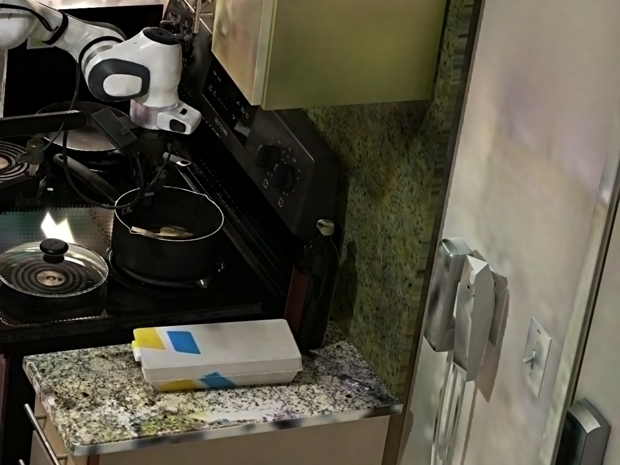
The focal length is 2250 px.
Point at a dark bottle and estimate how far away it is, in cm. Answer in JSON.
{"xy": [318, 282], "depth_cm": 407.3}
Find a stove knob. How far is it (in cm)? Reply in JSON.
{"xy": [279, 175], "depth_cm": 412.5}
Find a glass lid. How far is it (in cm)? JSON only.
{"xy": [23, 273], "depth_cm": 407.0}
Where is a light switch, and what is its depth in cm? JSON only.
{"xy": [541, 343], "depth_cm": 360.3}
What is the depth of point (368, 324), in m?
4.12
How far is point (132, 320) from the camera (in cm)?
406.5
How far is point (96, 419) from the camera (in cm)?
386.9
